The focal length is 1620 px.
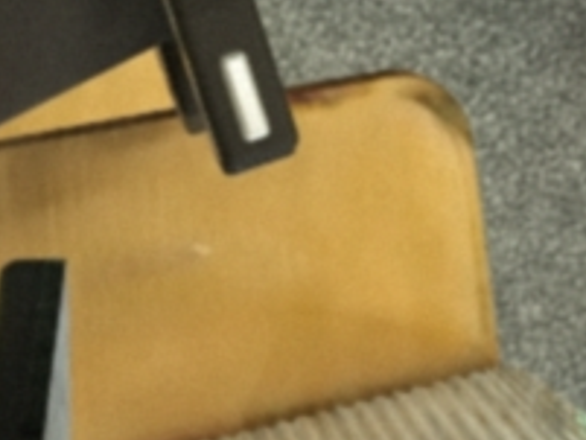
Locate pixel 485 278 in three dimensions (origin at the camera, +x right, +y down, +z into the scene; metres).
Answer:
(0.057, 0.018, 0.490)

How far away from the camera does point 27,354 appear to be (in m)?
0.13

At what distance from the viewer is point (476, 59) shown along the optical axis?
1.19 metres

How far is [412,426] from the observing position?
459 mm

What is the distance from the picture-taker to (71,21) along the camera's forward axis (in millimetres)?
353

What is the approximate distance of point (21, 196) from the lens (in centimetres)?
46.4

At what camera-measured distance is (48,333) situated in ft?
0.45

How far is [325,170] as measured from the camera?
0.48 meters

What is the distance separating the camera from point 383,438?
45.3cm

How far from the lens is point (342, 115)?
18.62 inches

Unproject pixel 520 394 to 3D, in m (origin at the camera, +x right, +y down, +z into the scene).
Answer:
(0.064, 0.050, 0.464)
